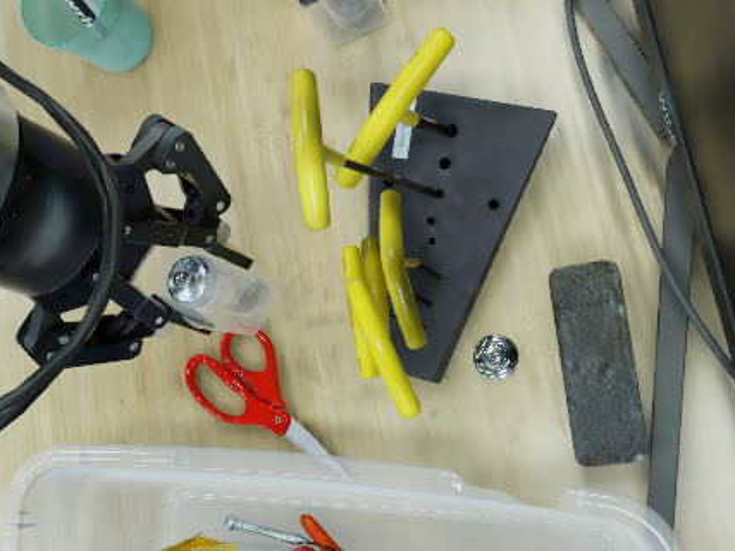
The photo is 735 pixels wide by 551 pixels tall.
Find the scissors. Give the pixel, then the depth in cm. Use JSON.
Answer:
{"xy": [272, 417], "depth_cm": 62.6}

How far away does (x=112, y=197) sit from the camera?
33.9 centimetres

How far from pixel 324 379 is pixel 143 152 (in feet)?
0.88

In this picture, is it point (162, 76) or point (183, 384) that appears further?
point (162, 76)

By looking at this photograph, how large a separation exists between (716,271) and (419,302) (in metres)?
0.20

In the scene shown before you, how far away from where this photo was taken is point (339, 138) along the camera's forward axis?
65.1cm

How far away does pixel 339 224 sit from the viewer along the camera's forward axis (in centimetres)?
64.1

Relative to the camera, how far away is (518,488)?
0.58 m

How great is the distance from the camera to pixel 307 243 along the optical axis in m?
0.65

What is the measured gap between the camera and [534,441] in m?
0.58

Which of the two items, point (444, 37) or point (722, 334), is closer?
point (444, 37)

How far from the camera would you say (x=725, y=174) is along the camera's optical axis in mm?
443

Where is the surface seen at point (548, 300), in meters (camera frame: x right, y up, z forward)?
(0.124, -0.017, 0.589)

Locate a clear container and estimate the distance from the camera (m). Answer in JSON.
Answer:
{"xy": [252, 310], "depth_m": 0.516}

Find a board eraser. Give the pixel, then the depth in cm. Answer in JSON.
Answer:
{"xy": [613, 393], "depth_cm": 54.0}

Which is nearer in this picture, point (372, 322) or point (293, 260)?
point (372, 322)

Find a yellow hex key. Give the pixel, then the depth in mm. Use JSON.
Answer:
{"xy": [400, 395], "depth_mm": 452}

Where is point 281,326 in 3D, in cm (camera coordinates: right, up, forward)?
(-6.5, -3.8, 64.4)

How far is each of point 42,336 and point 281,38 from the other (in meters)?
0.35

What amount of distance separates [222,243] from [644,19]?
0.926 feet

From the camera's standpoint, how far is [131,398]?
67.4 centimetres
